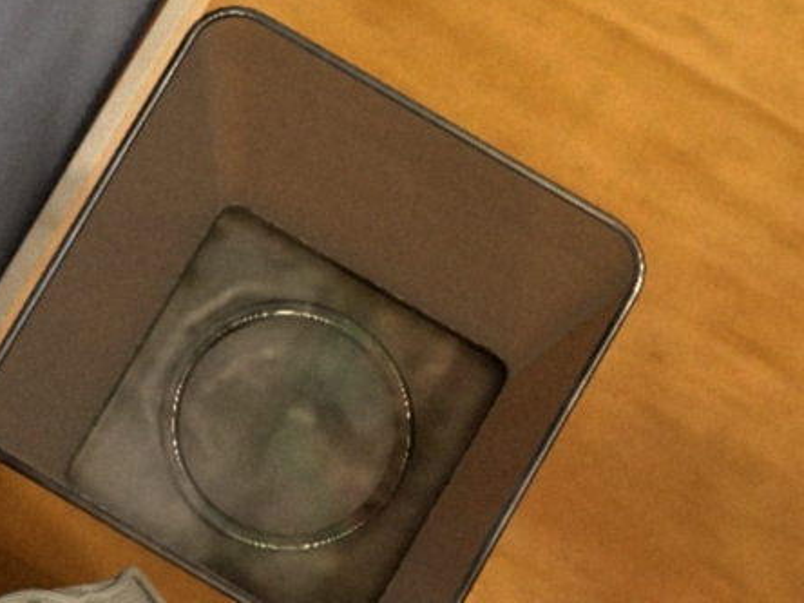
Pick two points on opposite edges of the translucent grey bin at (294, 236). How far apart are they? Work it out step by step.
True size ≈ 27.2 cm
Opposite edges: (79, 208), (537, 474)
Size in the image = √((537 - 79)² + (474 - 208)²) = 530 px
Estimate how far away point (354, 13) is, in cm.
214.0
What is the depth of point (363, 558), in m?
2.058
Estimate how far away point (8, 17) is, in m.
1.627
